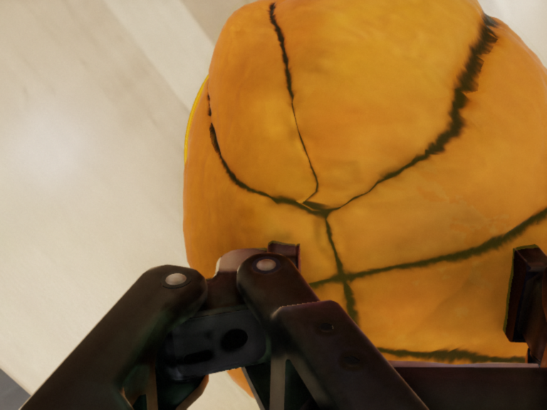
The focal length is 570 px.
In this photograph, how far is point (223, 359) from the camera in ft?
0.39

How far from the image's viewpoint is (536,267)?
128 mm

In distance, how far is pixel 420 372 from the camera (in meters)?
0.09

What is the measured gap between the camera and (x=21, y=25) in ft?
0.79

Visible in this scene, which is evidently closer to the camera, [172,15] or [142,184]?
[172,15]

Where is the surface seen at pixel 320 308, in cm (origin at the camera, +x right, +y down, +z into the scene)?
(0.8, 1.8, 9.7)

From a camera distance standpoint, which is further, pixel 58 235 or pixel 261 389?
pixel 58 235

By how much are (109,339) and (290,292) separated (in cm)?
3.4

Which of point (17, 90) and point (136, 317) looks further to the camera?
point (17, 90)

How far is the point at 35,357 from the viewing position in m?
0.31

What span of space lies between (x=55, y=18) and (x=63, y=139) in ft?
0.17

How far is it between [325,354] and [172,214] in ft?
0.65

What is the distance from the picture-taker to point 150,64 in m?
0.25

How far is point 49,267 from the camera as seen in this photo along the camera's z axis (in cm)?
28.8

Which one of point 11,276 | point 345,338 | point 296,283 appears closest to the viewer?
point 345,338

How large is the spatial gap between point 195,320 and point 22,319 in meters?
0.23

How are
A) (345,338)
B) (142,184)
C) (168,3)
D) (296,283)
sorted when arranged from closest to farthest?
1. (345,338)
2. (296,283)
3. (168,3)
4. (142,184)

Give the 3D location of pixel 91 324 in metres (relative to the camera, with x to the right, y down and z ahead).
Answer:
(-0.096, 0.063, 0.302)

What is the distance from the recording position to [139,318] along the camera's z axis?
102 millimetres

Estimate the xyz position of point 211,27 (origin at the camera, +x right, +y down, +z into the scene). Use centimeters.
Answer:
(-2.6, -7.5, 24.2)

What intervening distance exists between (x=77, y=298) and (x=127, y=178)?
0.07 meters

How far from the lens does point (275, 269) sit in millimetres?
118

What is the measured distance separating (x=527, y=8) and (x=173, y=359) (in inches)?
8.22
